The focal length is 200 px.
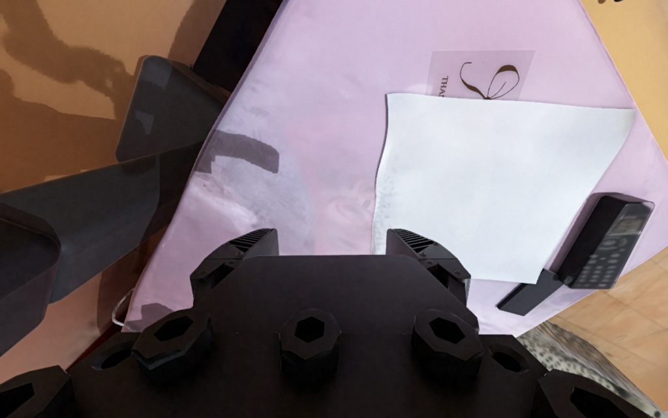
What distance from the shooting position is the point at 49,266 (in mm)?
281

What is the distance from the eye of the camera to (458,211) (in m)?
0.356

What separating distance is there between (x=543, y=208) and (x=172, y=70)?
3.585 ft

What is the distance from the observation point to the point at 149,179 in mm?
486

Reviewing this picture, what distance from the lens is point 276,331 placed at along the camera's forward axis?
0.050 m

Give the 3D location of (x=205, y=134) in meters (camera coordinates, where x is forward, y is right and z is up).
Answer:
(0.767, -0.488, 0.282)

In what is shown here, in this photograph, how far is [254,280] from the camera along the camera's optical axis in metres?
0.072

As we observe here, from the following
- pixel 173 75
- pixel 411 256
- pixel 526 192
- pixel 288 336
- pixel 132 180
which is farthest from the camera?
pixel 173 75

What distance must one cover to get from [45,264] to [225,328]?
43.2cm

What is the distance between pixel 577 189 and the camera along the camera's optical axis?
0.334m

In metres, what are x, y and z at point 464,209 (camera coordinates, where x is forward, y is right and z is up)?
(0.355, 0.230, -0.002)

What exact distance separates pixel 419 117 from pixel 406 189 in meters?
0.108

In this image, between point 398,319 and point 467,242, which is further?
point 467,242

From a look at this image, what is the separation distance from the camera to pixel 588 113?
28.6 centimetres

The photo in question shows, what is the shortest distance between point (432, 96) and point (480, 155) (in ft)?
0.393

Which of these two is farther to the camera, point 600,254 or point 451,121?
point 600,254

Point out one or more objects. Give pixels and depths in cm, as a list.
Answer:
- flat black slab (518, 302): 45.2 cm
- black remote control (607, 243): 35.0 cm
- white paper sheet (462, 183): 33.1 cm
- translucent bow sticker (490, 81): 26.9 cm

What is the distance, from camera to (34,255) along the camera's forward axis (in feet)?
0.867
